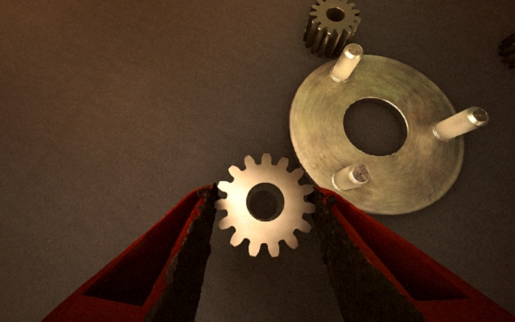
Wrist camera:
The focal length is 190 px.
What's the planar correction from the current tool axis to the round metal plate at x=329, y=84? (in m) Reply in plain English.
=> Aligning the claw with the round metal plate at x=329, y=84 in the gripper frame takes 0.058 meters to the right and 0.055 meters up.
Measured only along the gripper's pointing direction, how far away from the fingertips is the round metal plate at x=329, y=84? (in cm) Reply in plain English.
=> Along the tool axis, the round metal plate at x=329, y=84 sits beyond the tool tip by 9.5 centimeters.
